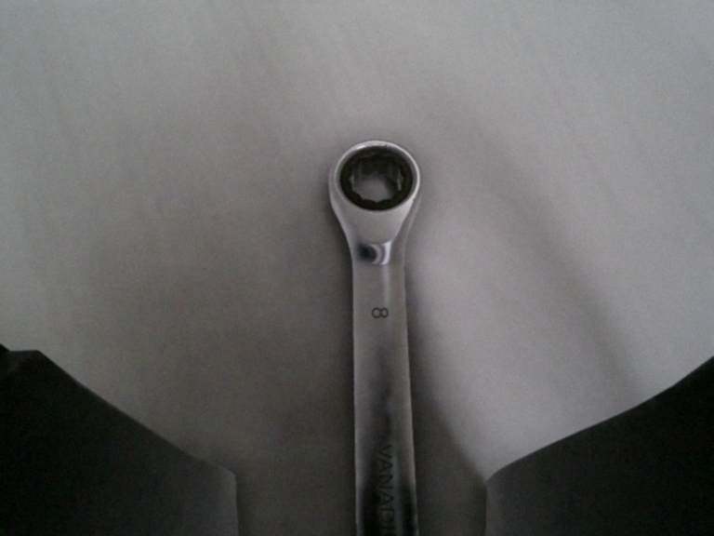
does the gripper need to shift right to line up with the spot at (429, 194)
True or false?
true
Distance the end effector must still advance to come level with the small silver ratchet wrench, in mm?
approx. 8 mm
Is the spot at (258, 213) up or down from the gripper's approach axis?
up
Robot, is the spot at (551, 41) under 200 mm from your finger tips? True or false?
true
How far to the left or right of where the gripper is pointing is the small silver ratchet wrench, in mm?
6 mm to the right
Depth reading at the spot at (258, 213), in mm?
approx. 118 mm
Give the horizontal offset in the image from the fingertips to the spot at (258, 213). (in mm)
21 mm to the left
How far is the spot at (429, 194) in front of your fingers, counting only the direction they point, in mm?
approx. 40 mm
